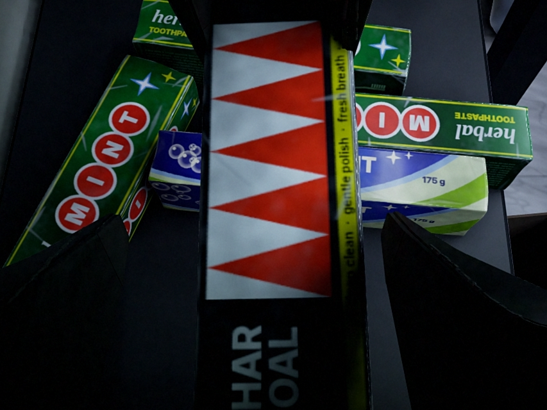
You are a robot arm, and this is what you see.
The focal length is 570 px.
If you measured from the camera, how much farther would the point at (401, 209) be than the point at (304, 380)? Answer in millimetres. Format: JSON Answer: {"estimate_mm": 195}
Quick one: depth of the green box at (472, 131)? Answer in millimetres. Format: JSON Answer: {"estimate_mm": 346}
how far is the green box at (472, 131) from the point at (287, 125) in real life
Answer in millimetres. Format: JSON Answer: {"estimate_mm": 218}
Which lies at a shorter distance from the camera: the point at (145, 36) or the point at (290, 206)? Format: JSON Answer: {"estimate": "point at (290, 206)"}
In this picture, how far from the camera is the point at (115, 157)? Answer in millimetres. Format: JSON Answer: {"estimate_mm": 360}
Give me the range from the camera to the point at (418, 277). Answer in millimetres. Format: JSON Answer: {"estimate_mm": 118}
Calculate the distance from the point at (290, 206) to the point at (145, 36). Answer in millimetres. Format: JSON Answer: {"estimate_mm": 262}
